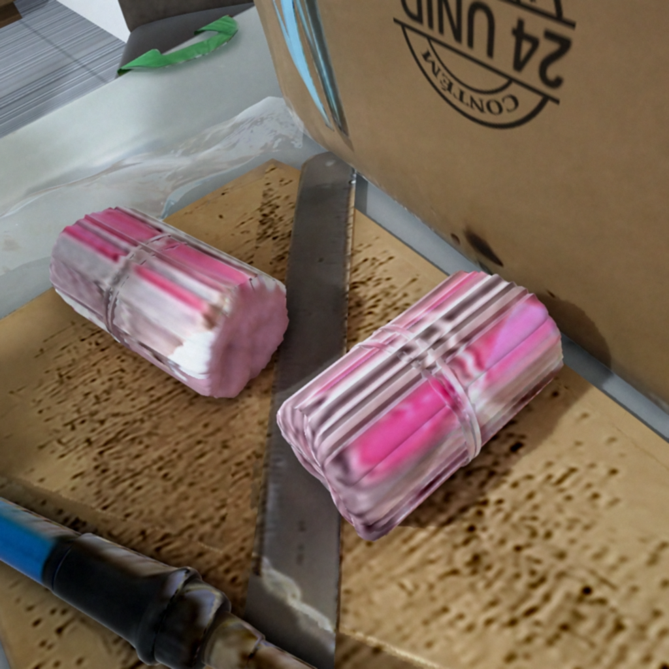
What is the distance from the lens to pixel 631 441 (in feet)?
0.538

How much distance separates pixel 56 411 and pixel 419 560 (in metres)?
0.143

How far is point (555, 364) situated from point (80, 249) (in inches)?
6.41

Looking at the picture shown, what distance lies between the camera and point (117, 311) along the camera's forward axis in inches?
6.72

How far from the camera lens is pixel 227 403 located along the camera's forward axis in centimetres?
18.8

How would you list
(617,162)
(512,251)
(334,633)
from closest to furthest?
(617,162), (334,633), (512,251)

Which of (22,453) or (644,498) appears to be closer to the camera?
(644,498)

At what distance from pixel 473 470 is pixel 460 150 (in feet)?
0.343

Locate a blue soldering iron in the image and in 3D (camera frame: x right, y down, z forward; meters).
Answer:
[195, 638], at (-0.035, 0.077, 0.128)

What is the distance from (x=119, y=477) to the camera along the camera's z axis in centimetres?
17.6

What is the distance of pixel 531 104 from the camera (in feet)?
0.417

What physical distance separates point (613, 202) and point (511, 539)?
9.9cm

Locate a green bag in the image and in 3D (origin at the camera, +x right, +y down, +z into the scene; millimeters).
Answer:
(228, 29), at (-73, -211, 351)

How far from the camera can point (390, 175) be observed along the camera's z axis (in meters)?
0.220

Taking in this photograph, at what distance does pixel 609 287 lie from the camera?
0.496 feet

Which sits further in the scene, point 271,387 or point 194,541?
point 271,387

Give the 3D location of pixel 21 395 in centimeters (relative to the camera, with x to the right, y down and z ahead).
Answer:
(-12.3, 2.4, 19.9)

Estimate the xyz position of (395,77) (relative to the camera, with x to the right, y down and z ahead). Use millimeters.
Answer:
(20, -85, 168)

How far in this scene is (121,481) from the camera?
0.175 metres
